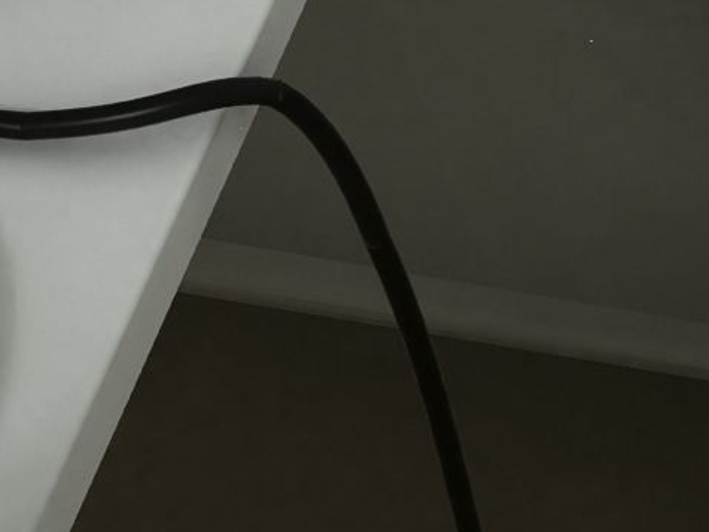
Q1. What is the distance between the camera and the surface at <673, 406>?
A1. about 5.2 ft

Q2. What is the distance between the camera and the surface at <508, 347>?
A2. about 5.3 ft

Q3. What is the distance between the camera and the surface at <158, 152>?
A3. about 2.3 ft

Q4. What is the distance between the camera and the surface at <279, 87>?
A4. about 2.3 ft

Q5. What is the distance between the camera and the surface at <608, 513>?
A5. about 5.1 ft

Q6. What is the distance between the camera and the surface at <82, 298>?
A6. about 2.3 ft

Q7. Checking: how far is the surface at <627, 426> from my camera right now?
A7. about 5.2 ft

